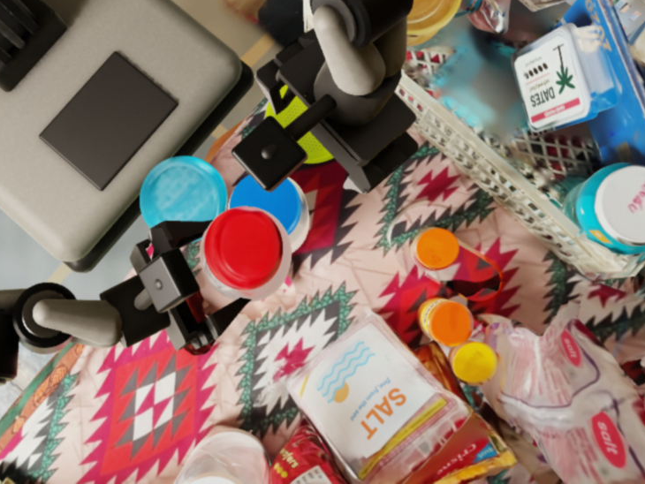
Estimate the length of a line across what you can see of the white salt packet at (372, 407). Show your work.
Physical span ~ 14.8 cm
Endpoints: (327, 449), (422, 362)
Apparent span = sqrt((422 - 327)**2 + (449 - 362)**2) = 129 px
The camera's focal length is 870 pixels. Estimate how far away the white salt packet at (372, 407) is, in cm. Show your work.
Depth = focal length * physical span / apparent span = 870 * 14.8 / 129 = 99.8 cm
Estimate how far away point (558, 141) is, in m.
1.111
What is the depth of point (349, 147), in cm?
67.1
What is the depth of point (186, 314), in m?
0.838
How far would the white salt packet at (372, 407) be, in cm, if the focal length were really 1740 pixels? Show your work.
Depth = focal length * physical span / apparent span = 1740 * 14.8 / 129 = 199.6 cm
